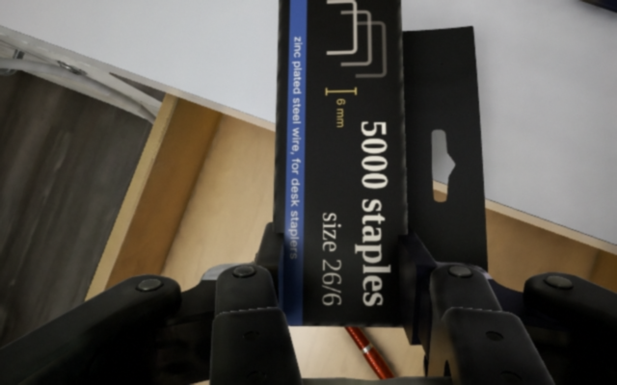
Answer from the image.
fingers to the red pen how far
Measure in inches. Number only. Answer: 10.1
